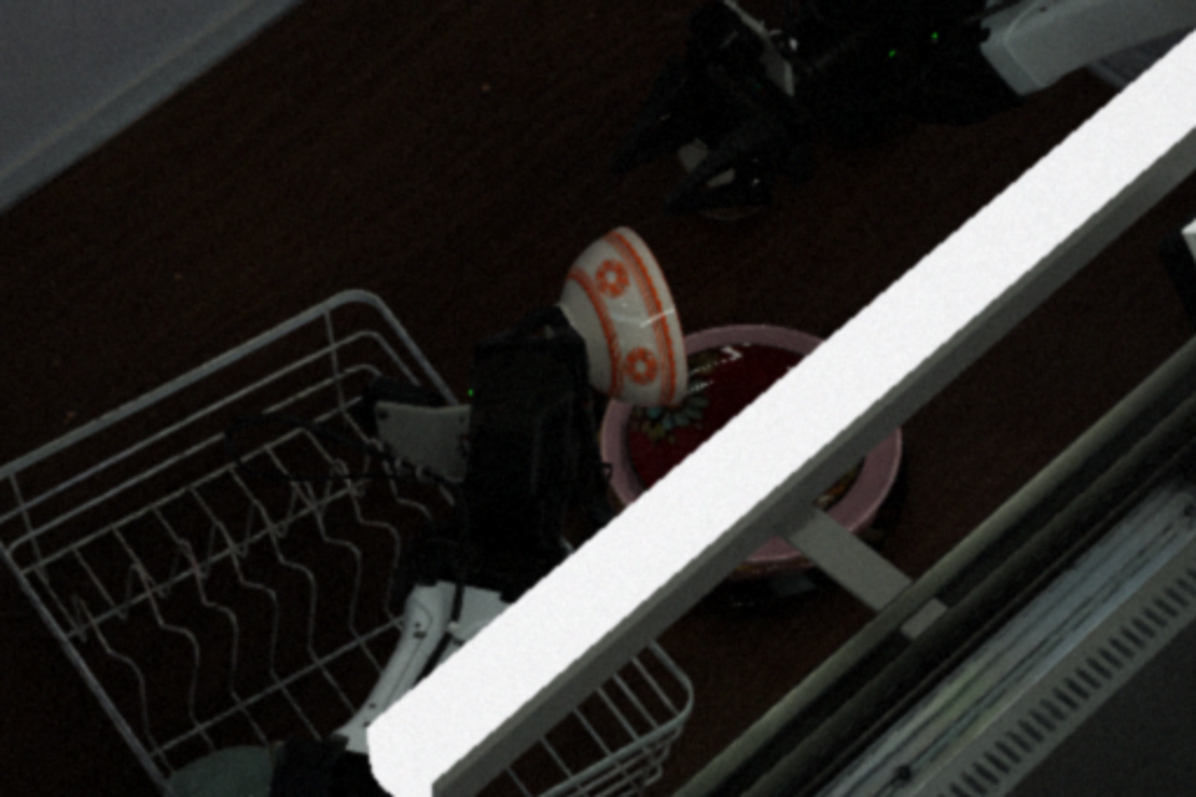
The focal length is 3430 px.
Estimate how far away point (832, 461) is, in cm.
139.9
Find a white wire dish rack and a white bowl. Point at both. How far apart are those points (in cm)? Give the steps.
White wire dish rack: at (78, 435), depth ≈ 223.4 cm
White bowl: at (650, 368), depth ≈ 207.3 cm
Gap across the image ≈ 36.9 cm
Depth gap = 223.4 − 207.3 = 16.1 cm
Distance = √(gap across the image² + depth gap²) = √(36.9² + 16.1²) = 40.3 cm
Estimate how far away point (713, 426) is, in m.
2.30
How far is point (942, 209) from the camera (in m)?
2.48
